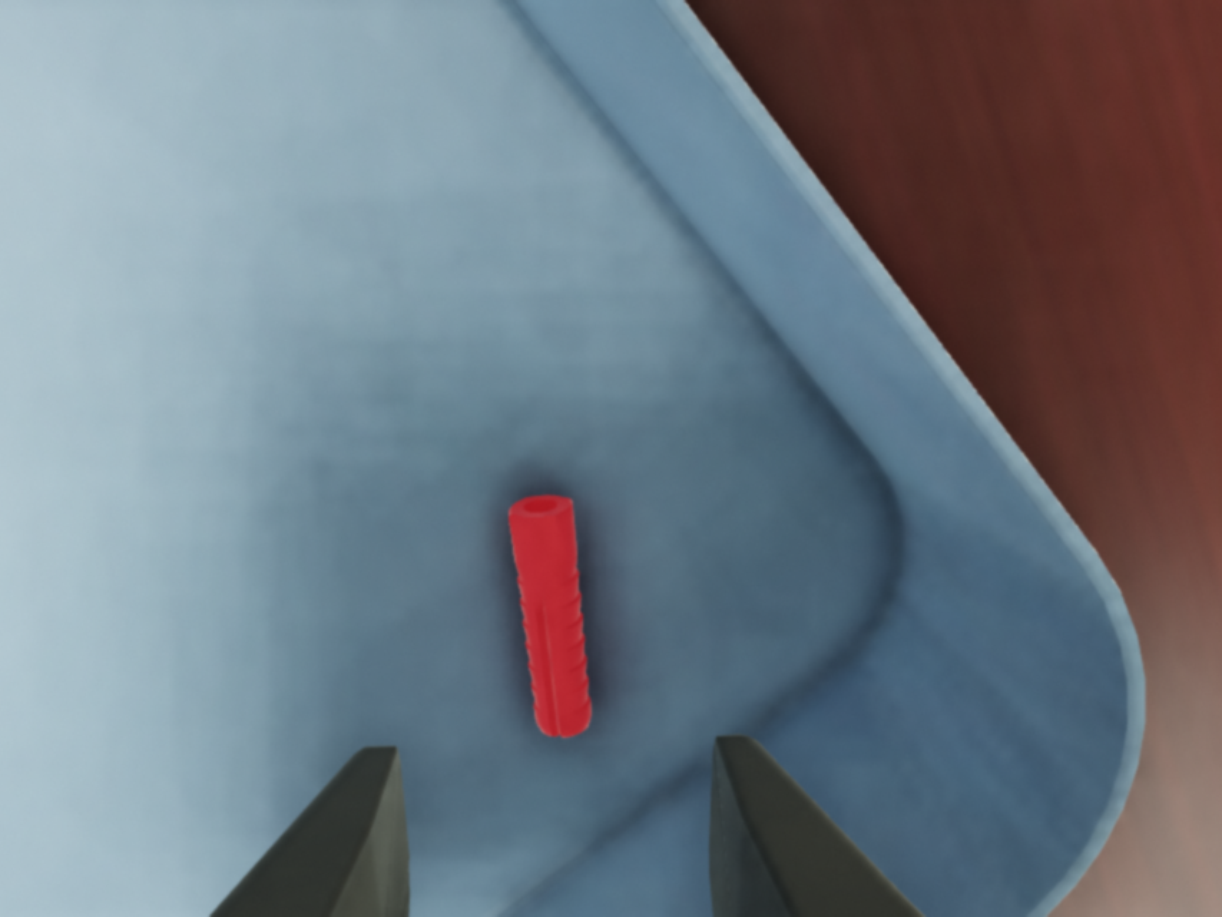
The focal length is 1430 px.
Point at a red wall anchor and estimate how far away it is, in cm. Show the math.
Position in the image: (536, 543)
Endpoints: (539, 495), (563, 737)
Apparent size = sqrt((563 - 539)^2 + (737 - 495)^2) = 243 px
True size ≈ 2.5 cm
Distance = focal length * true size / apparent size = 1430 * 2.5 / 243 = 14.7 cm
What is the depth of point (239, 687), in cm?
14.8
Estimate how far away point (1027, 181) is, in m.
0.140
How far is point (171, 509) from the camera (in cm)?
14.1
